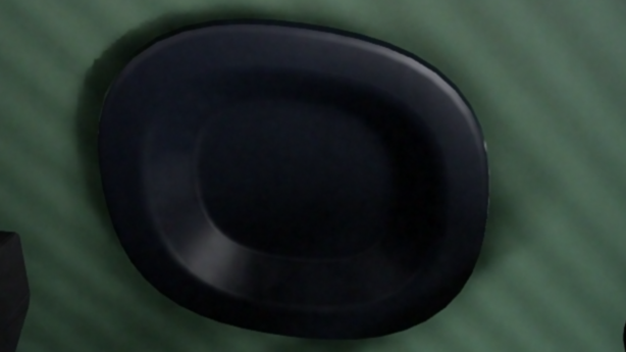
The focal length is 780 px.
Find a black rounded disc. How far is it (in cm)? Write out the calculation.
Location: (230, 124)
Edge pixels: (98, 157), (489, 201)
Size in the image = sqrt((489 - 98)**2 + (201 - 157)**2) = 393 px
Actual size ~ 6.2 cm
Distance from the camera = focal length * actual size / size in the image = 780 * 6.2 / 393 = 12.3 cm
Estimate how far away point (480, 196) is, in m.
0.12
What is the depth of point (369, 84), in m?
0.11
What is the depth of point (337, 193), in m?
0.13
